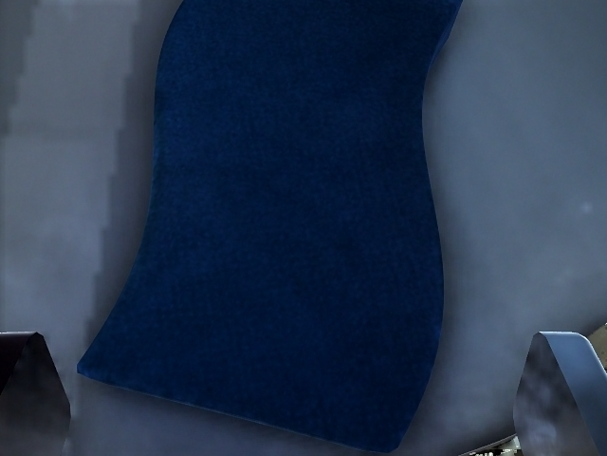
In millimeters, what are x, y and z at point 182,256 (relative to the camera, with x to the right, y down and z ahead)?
(-25, 6, 118)

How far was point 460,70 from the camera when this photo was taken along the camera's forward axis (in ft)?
0.509

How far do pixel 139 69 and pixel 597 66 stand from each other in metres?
0.122

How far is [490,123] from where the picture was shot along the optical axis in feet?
0.491

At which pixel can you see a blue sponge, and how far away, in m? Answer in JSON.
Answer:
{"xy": [328, 193], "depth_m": 0.123}

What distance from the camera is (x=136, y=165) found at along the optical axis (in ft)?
0.473

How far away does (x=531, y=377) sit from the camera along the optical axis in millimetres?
84

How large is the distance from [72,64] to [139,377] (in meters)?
0.090

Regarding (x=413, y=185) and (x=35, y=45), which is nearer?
(x=413, y=185)

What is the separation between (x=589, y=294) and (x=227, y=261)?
0.273 feet

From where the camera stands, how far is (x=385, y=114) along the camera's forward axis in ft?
0.428

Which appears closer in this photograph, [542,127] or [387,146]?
[387,146]

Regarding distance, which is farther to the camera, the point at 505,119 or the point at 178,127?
the point at 505,119

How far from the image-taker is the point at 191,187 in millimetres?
123

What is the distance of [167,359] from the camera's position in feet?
0.364

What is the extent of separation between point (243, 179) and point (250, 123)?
1.4 centimetres

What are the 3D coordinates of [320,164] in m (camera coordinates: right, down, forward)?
(0.004, -0.014, 0.126)

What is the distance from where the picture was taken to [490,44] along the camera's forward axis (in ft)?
0.520
